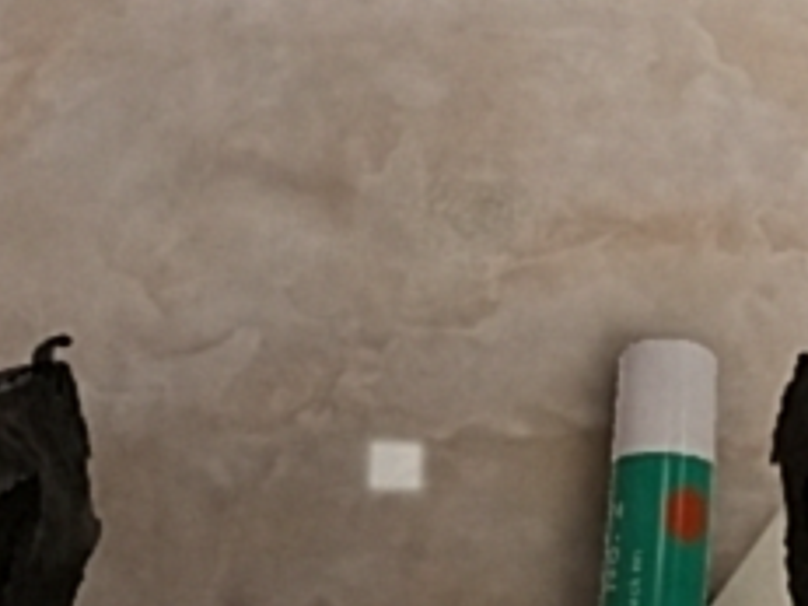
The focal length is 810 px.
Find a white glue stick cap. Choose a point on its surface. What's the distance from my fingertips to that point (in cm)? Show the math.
Where the fingertips would meet: at (426, 426), depth ≈ 8.0 cm
White glue stick cap: at (673, 394), depth ≈ 14.3 cm
Ahead = object depth − fingertip depth = 14.3 − 8.0 = 6.3 cm
Right of the fingertips ≈ 3.9 cm
Down from the fingertips ≈ 1.1 cm
Straight-line distance = √(ahead² + right² + down²) = √(6.3² + 3.9² + 1.1²) = 7.5 cm
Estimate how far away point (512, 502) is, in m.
0.15
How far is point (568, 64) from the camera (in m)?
0.20
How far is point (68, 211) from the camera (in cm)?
17.5
